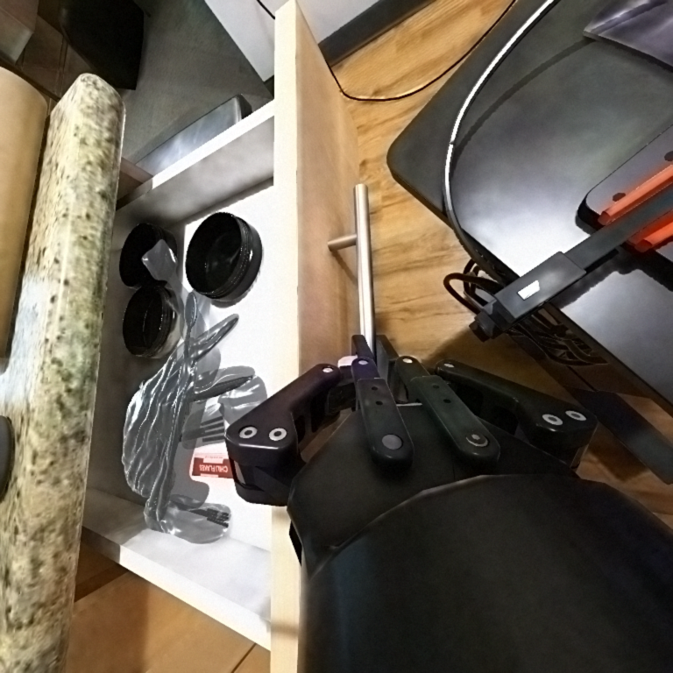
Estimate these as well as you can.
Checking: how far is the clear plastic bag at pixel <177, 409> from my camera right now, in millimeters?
Maybe 278mm.
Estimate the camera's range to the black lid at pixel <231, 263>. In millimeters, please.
The depth is 301mm.
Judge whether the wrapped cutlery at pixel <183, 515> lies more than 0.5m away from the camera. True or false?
False.
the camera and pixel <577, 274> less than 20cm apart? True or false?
True.
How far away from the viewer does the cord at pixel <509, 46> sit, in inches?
The camera is 6.0in from the cord at pixel <509, 46>.
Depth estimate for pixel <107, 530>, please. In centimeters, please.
Roughly 27.6cm.
